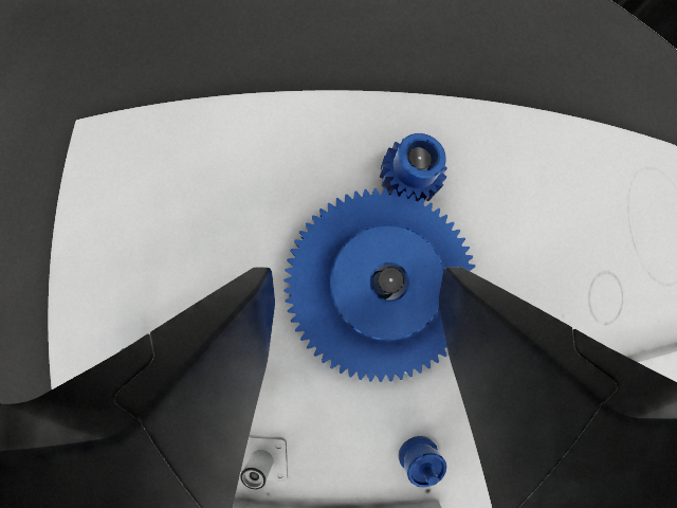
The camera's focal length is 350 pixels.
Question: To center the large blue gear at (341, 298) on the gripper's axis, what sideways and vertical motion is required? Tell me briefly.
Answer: Go 0.2 inches to the left and 0.4 inches down.

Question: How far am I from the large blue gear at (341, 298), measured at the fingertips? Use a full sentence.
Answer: Measured at the fingertips, my distance to the large blue gear at (341, 298) is 0.7 inches.

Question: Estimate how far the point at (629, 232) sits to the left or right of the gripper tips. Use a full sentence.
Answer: The left-right offset of the point at (629, 232) with respect to the end effector is 5.1 inches to the right.

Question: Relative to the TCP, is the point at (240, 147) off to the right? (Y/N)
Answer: N

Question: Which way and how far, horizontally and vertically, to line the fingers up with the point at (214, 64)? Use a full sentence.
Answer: Lining the jaws up with the point at (214, 64) requires a translation of 2.4 inches to the left and 2.4 inches up.

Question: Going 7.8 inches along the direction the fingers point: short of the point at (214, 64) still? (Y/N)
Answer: N

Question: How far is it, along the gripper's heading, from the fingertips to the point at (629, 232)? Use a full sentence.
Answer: The approach depth from the fingertips to the point at (629, 232) is about 1.8 inches.

